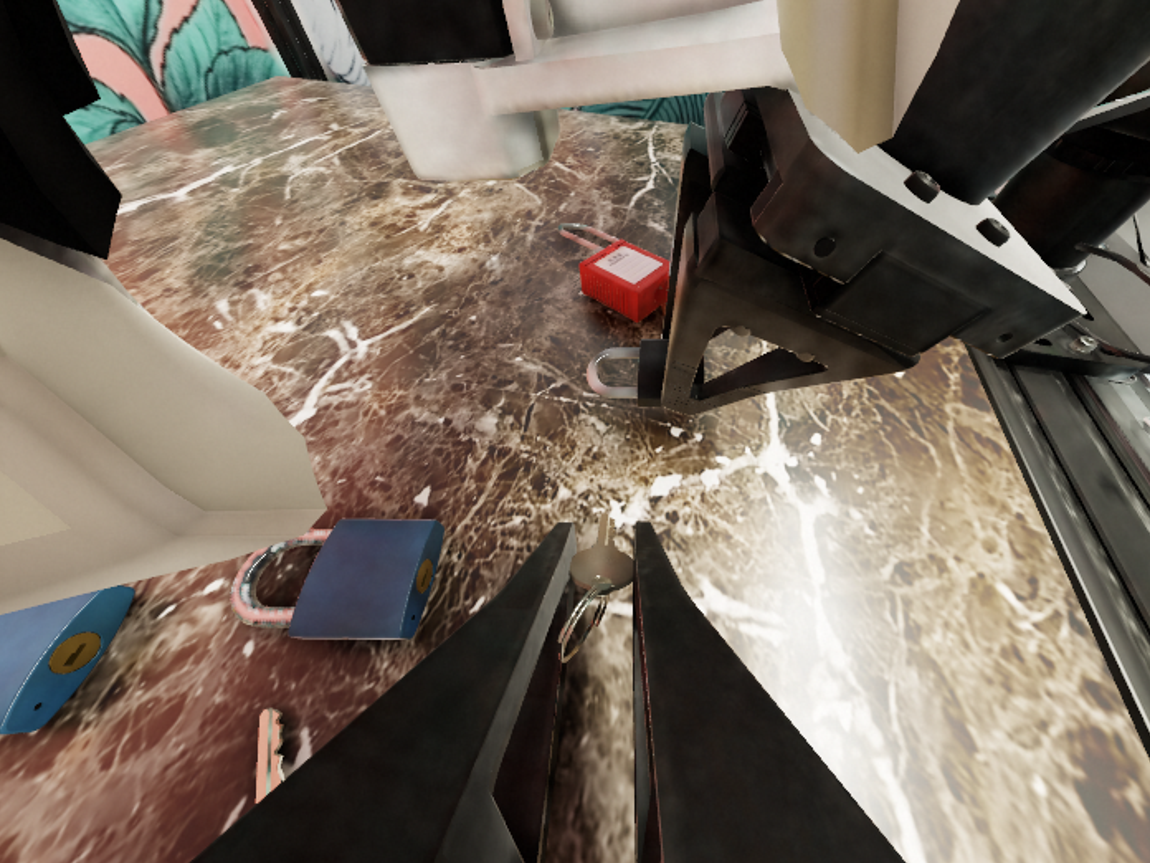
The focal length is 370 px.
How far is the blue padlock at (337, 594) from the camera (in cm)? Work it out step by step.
True size: about 3.8 cm
Edge pixels: (337, 522), (337, 639)
Apparent size = 639 - 522 = 117 px
Distance from the camera = focal length * true size / apparent size = 370 * 3.8 / 117 = 12.0 cm
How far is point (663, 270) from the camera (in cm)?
21.3
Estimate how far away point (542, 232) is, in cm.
27.3
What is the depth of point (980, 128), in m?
0.06
